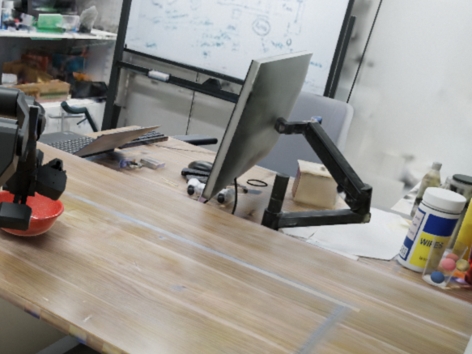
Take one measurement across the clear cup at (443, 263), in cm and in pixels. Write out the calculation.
Actual size ~ 13.1 cm
Endpoints: (436, 285), (452, 238)
Size in pixels = sqrt((452 - 436)**2 + (285 - 238)**2) = 50 px
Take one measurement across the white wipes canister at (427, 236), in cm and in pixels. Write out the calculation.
Actual size ~ 23.3 cm
Endpoints: (413, 270), (448, 189)
Size in pixels = sqrt((448 - 413)**2 + (270 - 189)**2) = 88 px
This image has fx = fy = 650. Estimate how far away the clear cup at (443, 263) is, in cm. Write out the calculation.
Distance = focal length * actual size / size in pixels = 650 * 13.1 / 50 = 170.3 cm
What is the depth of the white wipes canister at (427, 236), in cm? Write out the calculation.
Distance = focal length * actual size / size in pixels = 650 * 23.3 / 88 = 172.1 cm
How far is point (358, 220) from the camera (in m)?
1.701
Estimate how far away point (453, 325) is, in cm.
128.9
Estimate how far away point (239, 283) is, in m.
1.301
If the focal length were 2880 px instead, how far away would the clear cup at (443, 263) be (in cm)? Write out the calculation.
Distance = focal length * actual size / size in pixels = 2880 * 13.1 / 50 = 754.6 cm
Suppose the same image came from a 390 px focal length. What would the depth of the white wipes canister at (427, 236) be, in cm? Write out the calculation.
Distance = focal length * actual size / size in pixels = 390 * 23.3 / 88 = 103.3 cm
